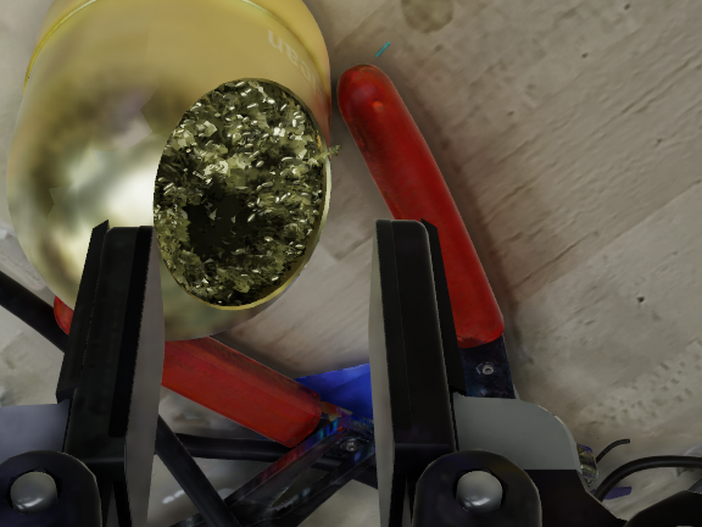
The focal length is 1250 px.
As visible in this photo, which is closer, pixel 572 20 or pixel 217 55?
pixel 217 55

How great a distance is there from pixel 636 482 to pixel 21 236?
0.226 meters

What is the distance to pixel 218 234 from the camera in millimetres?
250

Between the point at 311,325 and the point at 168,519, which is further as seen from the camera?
the point at 168,519

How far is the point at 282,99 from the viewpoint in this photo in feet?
0.807

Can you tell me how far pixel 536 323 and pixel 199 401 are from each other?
0.094 meters

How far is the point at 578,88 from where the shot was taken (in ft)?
0.963

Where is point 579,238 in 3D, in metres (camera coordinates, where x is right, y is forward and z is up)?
(0.058, 0.325, 0.006)

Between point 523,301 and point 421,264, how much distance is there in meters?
0.197

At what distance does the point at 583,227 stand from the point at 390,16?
81 millimetres

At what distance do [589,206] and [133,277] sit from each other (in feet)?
0.636

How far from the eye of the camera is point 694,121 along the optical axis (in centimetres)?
30.1

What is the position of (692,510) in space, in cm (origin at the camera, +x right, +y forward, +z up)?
(3.1, 11.9, -2.3)

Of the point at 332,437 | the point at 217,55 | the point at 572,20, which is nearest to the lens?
the point at 217,55

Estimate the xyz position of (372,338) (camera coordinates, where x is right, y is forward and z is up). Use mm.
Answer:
(3, 159, -9)

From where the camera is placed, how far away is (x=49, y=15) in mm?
263

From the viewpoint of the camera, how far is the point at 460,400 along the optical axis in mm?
135

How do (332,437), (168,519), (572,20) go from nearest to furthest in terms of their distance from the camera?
(572,20) < (332,437) < (168,519)

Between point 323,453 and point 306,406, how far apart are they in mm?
13

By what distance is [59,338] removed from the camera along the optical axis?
0.321 meters

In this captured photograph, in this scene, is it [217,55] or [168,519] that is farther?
[168,519]

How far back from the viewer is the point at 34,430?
131mm

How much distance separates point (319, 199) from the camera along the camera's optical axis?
0.256m
